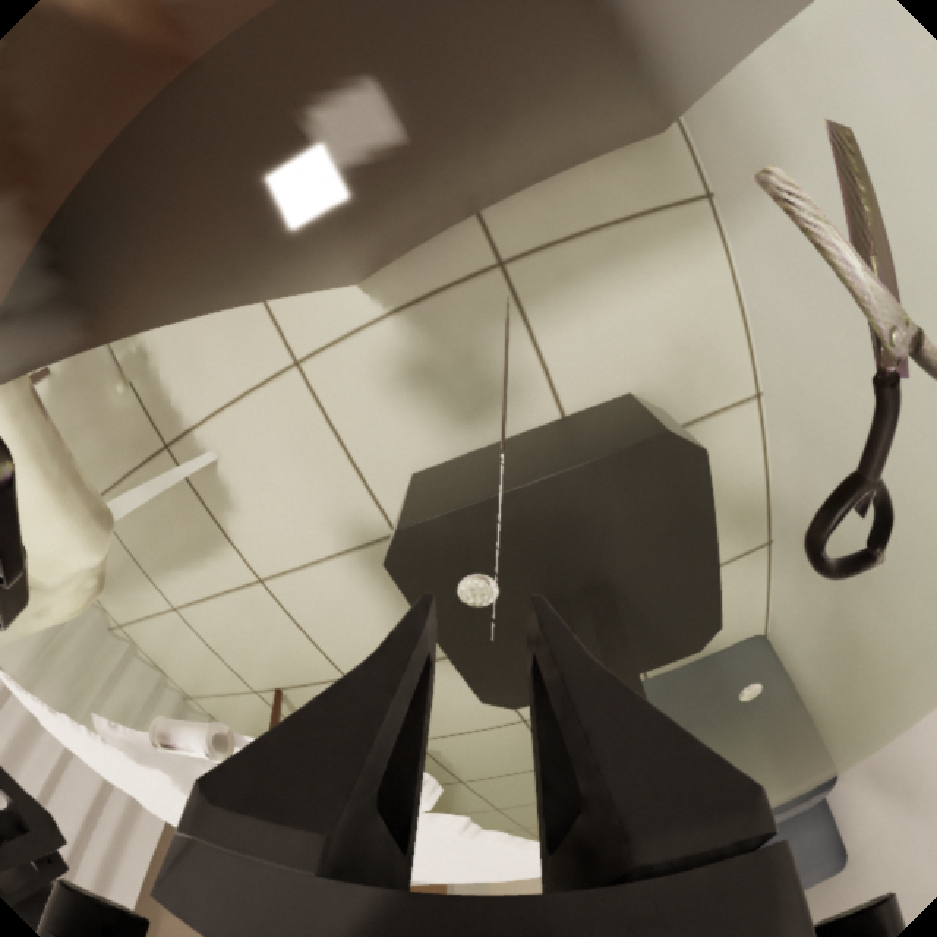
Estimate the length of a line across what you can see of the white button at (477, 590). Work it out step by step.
True span: about 1.1 cm
Endpoints: (458, 590), (499, 590)
Span in pixels = 499 - 458 = 41 px
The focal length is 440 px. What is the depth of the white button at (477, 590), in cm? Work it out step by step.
Distance = focal length * true span / span in pixels = 440 * 1.1 / 41 = 11.8 cm
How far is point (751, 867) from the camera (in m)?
0.024
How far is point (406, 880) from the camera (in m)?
0.062
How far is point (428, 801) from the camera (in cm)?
18.0
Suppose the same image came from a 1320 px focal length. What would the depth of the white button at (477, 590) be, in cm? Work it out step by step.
Distance = focal length * true span / span in pixels = 1320 * 1.1 / 41 = 35.4 cm
